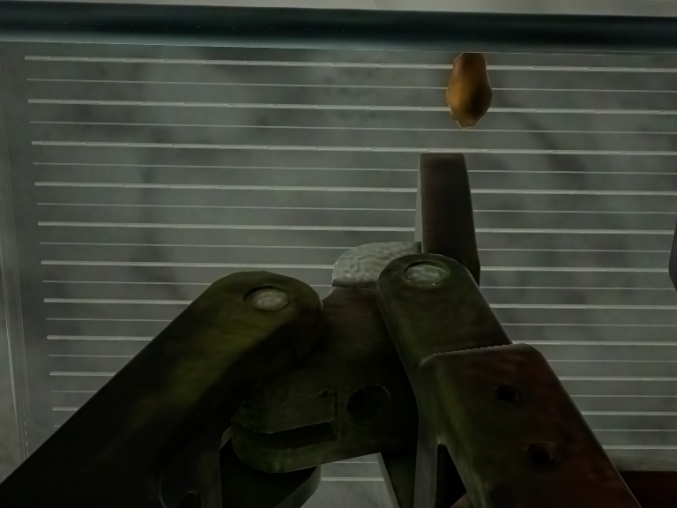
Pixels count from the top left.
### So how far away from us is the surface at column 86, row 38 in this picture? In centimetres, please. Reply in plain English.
It's roughly 11.2 cm from the lens.

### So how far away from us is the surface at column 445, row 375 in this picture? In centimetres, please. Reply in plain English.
It's roughly 9.7 cm from the lens.

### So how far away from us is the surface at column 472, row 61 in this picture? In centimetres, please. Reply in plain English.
It's roughly 22.6 cm from the lens.

